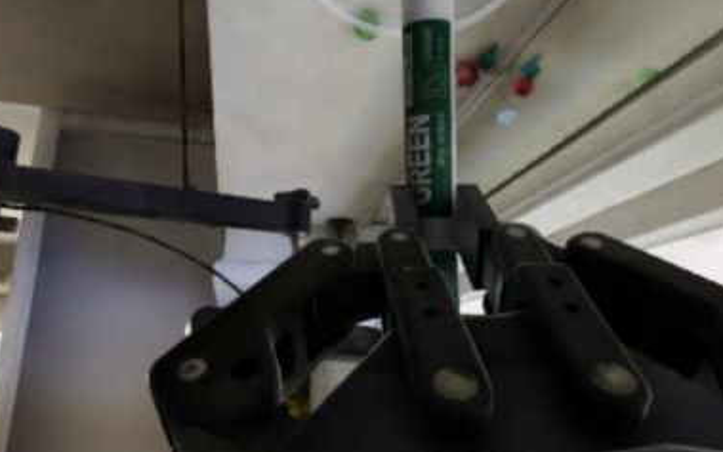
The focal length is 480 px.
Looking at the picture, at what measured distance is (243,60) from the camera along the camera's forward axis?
2.542 feet

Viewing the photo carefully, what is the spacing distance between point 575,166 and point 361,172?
0.670m

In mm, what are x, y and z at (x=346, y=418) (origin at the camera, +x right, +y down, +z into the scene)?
(-2, 32, 76)

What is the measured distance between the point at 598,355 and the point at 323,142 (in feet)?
3.248

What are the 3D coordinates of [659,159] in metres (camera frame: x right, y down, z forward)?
(0.285, -0.062, 0.455)

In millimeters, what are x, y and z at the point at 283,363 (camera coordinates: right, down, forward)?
(-18, 33, 110)

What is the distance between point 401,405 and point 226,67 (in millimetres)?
803

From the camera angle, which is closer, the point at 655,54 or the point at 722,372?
the point at 722,372

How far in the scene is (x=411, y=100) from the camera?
16.0cm

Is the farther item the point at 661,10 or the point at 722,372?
the point at 661,10

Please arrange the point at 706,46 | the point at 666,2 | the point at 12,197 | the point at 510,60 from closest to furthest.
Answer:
the point at 12,197, the point at 706,46, the point at 666,2, the point at 510,60

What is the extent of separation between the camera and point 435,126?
6.20 inches

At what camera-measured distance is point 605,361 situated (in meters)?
0.077

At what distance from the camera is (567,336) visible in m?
0.083

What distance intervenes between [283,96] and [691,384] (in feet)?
2.806

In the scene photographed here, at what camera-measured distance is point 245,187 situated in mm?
1290

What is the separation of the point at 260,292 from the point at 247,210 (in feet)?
1.042

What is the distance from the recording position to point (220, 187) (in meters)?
1.289

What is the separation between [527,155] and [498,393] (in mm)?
664

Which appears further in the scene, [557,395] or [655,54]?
[655,54]

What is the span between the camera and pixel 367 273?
121 millimetres

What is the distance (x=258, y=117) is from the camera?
94.2 cm

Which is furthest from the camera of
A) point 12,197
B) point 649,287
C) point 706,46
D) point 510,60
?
point 510,60
